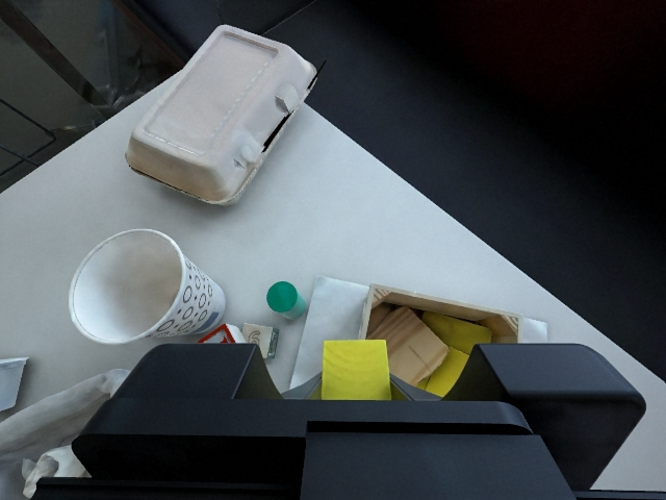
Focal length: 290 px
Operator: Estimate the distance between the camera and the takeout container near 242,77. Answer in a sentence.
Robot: The z-distance from the camera to the takeout container near 242,77 is 13.4 inches.
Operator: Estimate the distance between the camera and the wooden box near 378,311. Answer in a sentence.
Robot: The z-distance from the camera to the wooden box near 378,311 is 12.2 inches.
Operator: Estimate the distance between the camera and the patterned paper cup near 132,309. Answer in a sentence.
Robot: The z-distance from the camera to the patterned paper cup near 132,309 is 10.8 inches.
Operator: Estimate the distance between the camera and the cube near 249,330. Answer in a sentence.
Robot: The z-distance from the camera to the cube near 249,330 is 11.4 inches.
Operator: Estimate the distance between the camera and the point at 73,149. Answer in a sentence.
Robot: The z-distance from the camera to the point at 73,149 is 16.2 inches.
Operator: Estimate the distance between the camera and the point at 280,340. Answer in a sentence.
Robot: The z-distance from the camera to the point at 280,340 is 12.4 inches.
